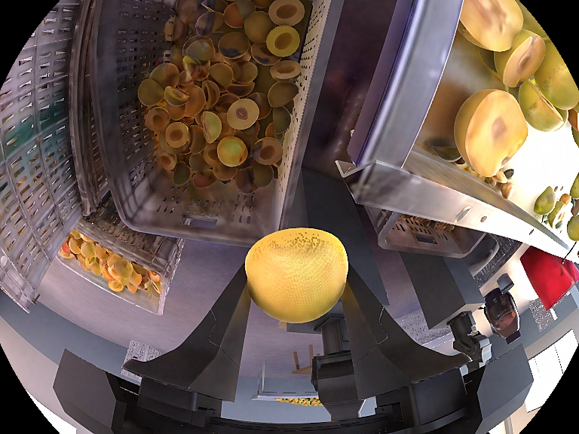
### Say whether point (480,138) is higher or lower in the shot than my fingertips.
Higher

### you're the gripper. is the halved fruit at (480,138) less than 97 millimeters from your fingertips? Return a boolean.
False

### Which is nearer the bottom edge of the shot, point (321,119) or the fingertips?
The fingertips

